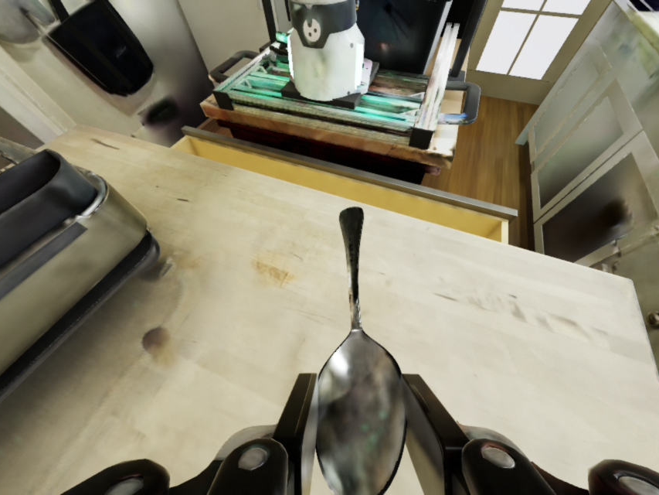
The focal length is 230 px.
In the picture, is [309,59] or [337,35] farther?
[309,59]

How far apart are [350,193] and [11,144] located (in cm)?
50.3

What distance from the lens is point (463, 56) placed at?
0.563 m

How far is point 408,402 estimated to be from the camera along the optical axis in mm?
74

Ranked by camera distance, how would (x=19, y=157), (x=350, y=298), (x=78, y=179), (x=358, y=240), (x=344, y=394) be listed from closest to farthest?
1. (x=344, y=394)
2. (x=350, y=298)
3. (x=358, y=240)
4. (x=78, y=179)
5. (x=19, y=157)

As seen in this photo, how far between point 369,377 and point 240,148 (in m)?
0.627

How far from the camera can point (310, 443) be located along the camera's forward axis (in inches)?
2.50

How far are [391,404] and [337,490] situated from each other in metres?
0.030

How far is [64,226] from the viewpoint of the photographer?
236 millimetres

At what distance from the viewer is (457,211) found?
0.465 m

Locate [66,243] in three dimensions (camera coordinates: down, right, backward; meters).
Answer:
(-0.004, -0.249, -0.241)

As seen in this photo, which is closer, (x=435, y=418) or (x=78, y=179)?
(x=435, y=418)

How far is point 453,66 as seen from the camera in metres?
0.589

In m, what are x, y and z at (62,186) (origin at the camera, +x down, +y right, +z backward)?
(-0.055, -0.240, -0.230)

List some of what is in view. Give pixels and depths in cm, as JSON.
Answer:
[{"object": "silver spoon", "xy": [365, 398], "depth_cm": 9.1}]

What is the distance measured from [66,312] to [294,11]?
0.536m

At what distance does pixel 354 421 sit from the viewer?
8.5 centimetres

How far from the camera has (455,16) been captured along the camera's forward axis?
73.0cm
